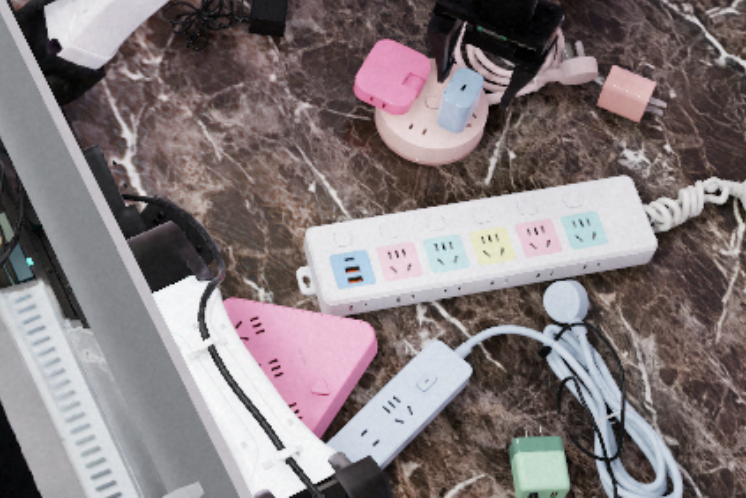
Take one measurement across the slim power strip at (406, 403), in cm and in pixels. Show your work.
True size ~ 4.5 cm
Endpoints: (388, 385), (426, 423)
Size in the image = sqrt((426 - 388)**2 + (423 - 385)**2) = 54 px
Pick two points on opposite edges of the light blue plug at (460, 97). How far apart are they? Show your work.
True size ~ 5.7 cm
Endpoints: (445, 128), (474, 71)
Size in the image = sqrt((474 - 445)**2 + (128 - 71)**2) = 64 px
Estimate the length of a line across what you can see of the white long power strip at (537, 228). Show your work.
True size ~ 8.1 cm
Endpoints: (531, 190), (546, 280)
Size in the image = sqrt((546 - 531)**2 + (280 - 190)**2) = 91 px
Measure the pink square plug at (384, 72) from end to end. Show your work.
True size ~ 5.9 cm
Endpoints: (363, 62), (421, 91)
Size in the image = sqrt((421 - 363)**2 + (91 - 62)**2) = 65 px
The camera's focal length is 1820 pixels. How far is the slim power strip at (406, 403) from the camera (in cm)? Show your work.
Distance from the camera = focal length * true size / size in the image = 1820 * 4.5 / 54 = 151.7 cm
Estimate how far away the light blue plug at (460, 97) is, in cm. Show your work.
Distance from the camera = focal length * true size / size in the image = 1820 * 5.7 / 64 = 162.1 cm
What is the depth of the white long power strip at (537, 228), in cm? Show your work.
Distance from the camera = focal length * true size / size in the image = 1820 * 8.1 / 91 = 162.0 cm
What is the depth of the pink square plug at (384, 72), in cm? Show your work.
Distance from the camera = focal length * true size / size in the image = 1820 * 5.9 / 65 = 165.2 cm
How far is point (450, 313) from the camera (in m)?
1.58
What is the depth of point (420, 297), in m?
1.57
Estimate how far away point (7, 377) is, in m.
1.53
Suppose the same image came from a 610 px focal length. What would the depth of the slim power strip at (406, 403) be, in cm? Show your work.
Distance from the camera = focal length * true size / size in the image = 610 * 4.5 / 54 = 50.8 cm
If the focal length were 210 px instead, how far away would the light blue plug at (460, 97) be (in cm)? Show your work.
Distance from the camera = focal length * true size / size in the image = 210 * 5.7 / 64 = 18.7 cm
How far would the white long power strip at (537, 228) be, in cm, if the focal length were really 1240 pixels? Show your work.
Distance from the camera = focal length * true size / size in the image = 1240 * 8.1 / 91 = 110.4 cm
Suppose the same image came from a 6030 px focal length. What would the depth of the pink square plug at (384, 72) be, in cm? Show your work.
Distance from the camera = focal length * true size / size in the image = 6030 * 5.9 / 65 = 547.3 cm
